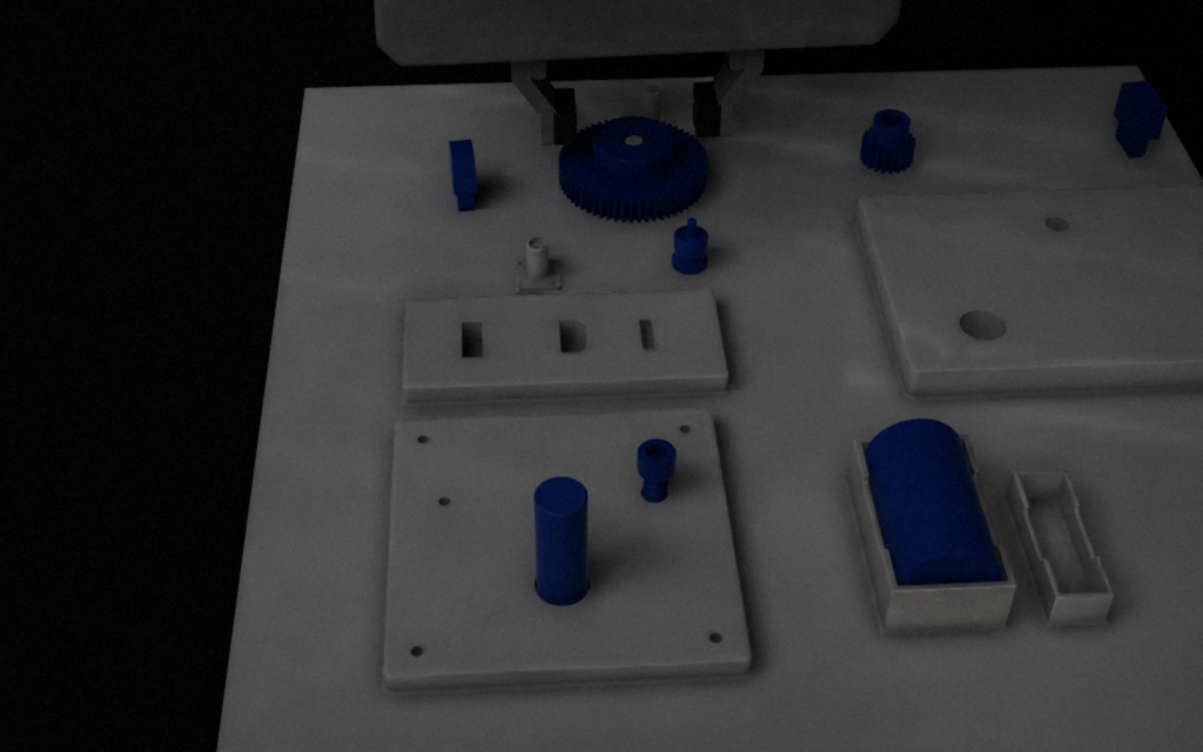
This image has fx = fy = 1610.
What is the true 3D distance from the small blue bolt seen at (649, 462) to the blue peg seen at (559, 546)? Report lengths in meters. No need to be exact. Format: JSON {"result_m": 0.05}
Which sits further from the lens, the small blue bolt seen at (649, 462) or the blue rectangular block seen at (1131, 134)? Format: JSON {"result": "blue rectangular block"}
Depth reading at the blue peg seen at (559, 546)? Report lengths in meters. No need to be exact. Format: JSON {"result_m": 0.48}
